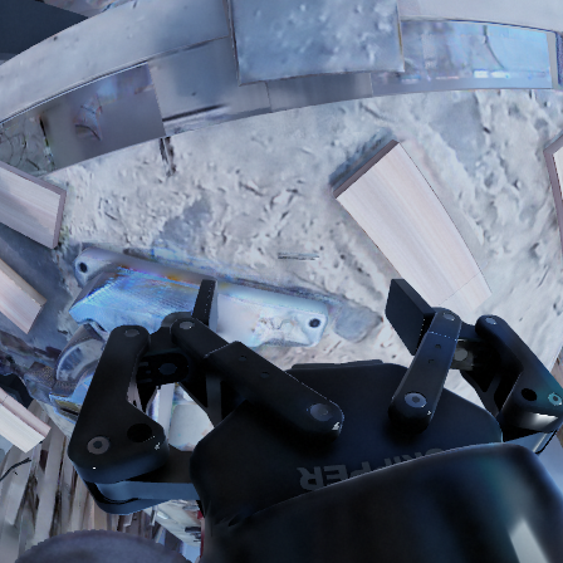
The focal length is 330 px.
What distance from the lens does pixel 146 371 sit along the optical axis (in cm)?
10.5

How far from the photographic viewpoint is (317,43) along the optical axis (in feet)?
0.652

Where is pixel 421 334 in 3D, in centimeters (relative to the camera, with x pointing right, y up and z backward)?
(5.9, -2.3, -13.2)

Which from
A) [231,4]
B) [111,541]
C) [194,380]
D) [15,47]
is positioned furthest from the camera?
[15,47]

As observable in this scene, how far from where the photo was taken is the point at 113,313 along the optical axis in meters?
0.285

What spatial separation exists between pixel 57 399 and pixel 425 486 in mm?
478

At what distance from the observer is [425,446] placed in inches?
2.78

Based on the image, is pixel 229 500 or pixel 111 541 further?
pixel 111 541

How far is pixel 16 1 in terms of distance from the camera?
29.1 centimetres

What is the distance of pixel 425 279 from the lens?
331mm

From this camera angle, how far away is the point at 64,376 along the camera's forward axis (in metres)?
0.379

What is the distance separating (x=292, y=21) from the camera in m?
0.189

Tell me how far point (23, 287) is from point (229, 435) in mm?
429

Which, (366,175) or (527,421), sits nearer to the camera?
(527,421)

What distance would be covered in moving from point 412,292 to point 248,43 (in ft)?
0.651

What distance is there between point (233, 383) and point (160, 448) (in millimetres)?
27

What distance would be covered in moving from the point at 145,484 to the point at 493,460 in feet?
0.229

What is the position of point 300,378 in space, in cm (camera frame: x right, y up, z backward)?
(0.6, -2.8, -9.4)

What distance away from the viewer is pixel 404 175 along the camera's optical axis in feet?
0.896

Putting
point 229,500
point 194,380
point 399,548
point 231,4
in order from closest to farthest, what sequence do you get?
point 399,548, point 229,500, point 194,380, point 231,4

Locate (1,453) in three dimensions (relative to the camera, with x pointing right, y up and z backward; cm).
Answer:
(-55.0, -38.3, -45.4)

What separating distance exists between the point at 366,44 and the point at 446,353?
0.225 metres

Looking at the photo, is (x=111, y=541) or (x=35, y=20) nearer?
(x=111, y=541)
